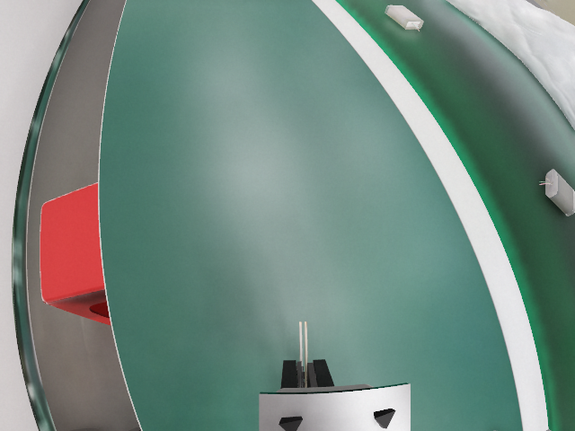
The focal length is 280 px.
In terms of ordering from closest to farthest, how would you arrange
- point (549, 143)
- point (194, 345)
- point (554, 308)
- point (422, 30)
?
point (194, 345)
point (554, 308)
point (549, 143)
point (422, 30)

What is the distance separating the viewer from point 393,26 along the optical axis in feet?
1.14

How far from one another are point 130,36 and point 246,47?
185mm

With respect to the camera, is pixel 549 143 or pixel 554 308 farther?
pixel 549 143

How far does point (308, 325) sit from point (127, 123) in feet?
0.82

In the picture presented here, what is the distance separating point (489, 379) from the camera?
17.1cm

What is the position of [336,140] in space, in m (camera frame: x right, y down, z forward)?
(0.044, -0.068, 0.247)

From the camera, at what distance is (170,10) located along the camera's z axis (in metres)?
0.33

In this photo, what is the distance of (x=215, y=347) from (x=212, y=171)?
0.448 feet

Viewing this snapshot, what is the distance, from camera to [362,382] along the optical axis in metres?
0.17

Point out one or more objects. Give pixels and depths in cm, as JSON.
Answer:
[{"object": "white charger shell", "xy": [558, 191], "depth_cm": 23.3}]

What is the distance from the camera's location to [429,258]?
0.21m

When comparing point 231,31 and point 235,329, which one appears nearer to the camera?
point 235,329

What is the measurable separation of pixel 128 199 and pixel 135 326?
0.10m

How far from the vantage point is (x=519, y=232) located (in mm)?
227

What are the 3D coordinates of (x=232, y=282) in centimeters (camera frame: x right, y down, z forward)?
(-3.9, 4.7, 19.4)

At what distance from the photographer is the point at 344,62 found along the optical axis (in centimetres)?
29.5

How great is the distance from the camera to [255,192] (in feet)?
0.73
